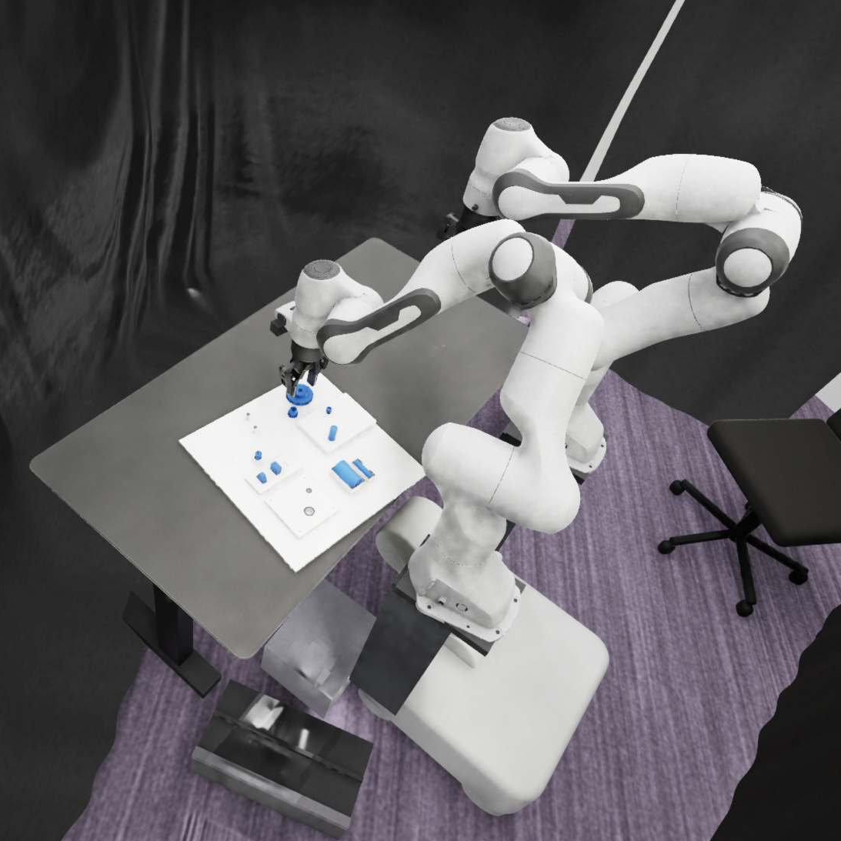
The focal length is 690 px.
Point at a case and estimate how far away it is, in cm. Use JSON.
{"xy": [261, 730], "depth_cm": 170.1}
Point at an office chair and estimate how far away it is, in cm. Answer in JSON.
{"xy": [795, 499], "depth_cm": 203.7}
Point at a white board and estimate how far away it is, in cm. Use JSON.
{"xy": [309, 498], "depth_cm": 141.1}
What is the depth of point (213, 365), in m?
1.630
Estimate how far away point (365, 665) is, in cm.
161.6
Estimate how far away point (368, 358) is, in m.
1.733
